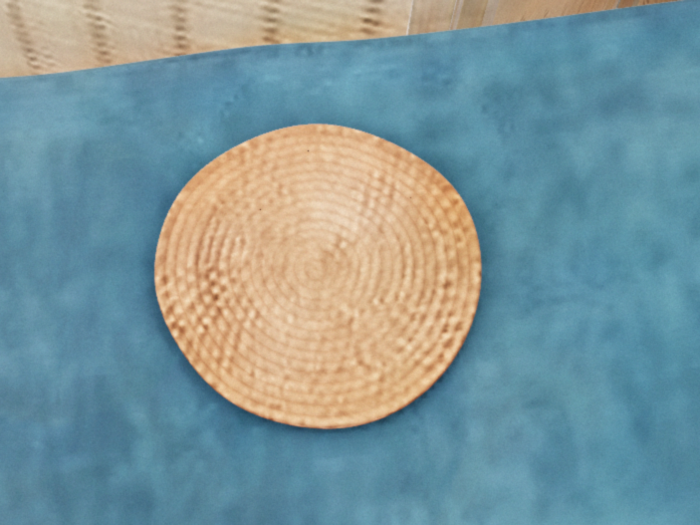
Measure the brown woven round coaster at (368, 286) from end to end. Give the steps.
Actual size ≈ 15.1 cm
Edges: (163, 224), (470, 327)
Apparent size = √((470 - 163)² + (327 - 224)²) = 324 px
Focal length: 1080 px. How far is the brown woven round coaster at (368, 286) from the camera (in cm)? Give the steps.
Depth = focal length · actual size / apparent size = 1080 · 15.1 / 324 = 50.3 cm
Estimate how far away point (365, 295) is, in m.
0.50
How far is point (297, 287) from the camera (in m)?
0.50
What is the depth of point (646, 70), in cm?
54.4
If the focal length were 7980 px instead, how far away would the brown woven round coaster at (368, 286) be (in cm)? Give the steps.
Depth = focal length · actual size / apparent size = 7980 · 15.1 / 324 = 371.9 cm
